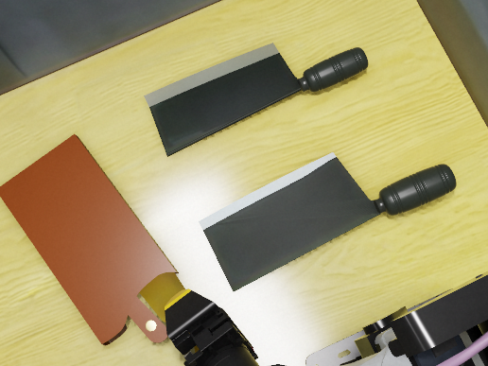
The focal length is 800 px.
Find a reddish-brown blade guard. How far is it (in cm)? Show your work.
Position in the image: (55, 202)
Endpoints: (35, 161), (163, 341)
Apparent size = sqrt((163 - 35)^2 + (341 - 161)^2) = 221 px
True size ≈ 26.8 cm
Depth = focal length * true size / apparent size = 800 * 26.8 / 221 = 97.0 cm
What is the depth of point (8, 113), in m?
1.007
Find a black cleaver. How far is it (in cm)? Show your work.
Position in the image: (183, 120)
Endpoints: (244, 53), (267, 106)
Apparent size = sqrt((267 - 244)^2 + (106 - 53)^2) = 58 px
True size ≈ 7.5 cm
Depth = focal length * true size / apparent size = 800 * 7.5 / 58 = 103.4 cm
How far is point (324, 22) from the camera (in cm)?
102.7
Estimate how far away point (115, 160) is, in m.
0.990
